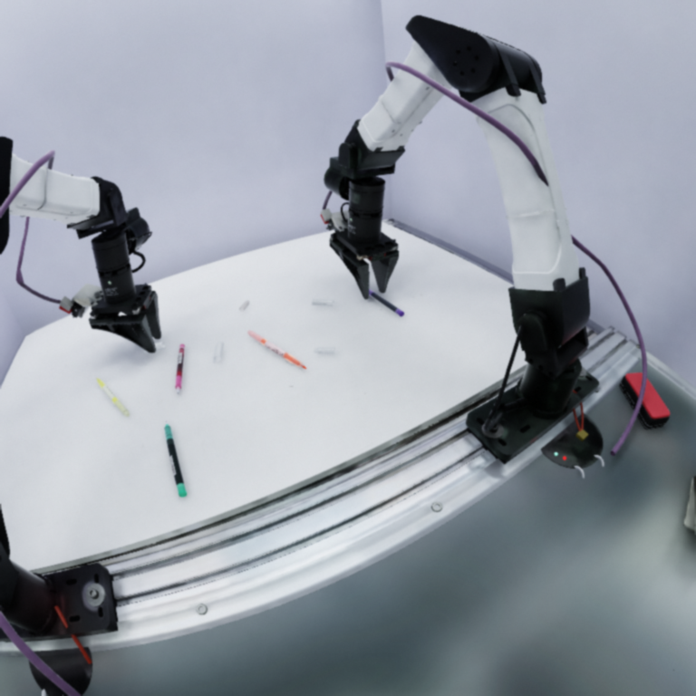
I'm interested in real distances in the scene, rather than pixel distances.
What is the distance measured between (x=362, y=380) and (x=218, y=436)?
200 millimetres

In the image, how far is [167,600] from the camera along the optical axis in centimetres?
23.1

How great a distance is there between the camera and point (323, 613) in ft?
0.750

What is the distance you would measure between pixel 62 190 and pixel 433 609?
580 mm

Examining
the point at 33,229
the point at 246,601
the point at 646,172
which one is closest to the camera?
the point at 246,601

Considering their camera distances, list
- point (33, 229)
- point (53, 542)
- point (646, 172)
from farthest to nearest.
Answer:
1. point (33, 229)
2. point (646, 172)
3. point (53, 542)

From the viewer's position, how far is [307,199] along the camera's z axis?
3.020 feet

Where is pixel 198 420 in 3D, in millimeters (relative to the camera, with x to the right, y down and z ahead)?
(-196, 95, 416)

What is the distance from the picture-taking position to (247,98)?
688 millimetres

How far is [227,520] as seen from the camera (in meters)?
0.325

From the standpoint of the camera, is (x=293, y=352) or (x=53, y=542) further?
(x=293, y=352)

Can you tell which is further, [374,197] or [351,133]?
[374,197]

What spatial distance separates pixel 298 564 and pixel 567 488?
0.281 m

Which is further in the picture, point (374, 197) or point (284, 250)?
point (284, 250)

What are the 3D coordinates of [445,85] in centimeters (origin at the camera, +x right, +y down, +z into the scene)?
(11.2, -30.1, 30.7)

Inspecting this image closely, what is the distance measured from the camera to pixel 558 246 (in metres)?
0.270

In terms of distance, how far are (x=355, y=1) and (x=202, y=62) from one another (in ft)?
1.523

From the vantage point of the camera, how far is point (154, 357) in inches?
21.04

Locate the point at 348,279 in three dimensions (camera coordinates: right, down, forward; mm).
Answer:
(1, -141, 702)

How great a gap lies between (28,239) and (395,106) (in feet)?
2.976

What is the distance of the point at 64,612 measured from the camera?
0.177m

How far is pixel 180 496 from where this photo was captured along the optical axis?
322 mm

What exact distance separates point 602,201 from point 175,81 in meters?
0.945
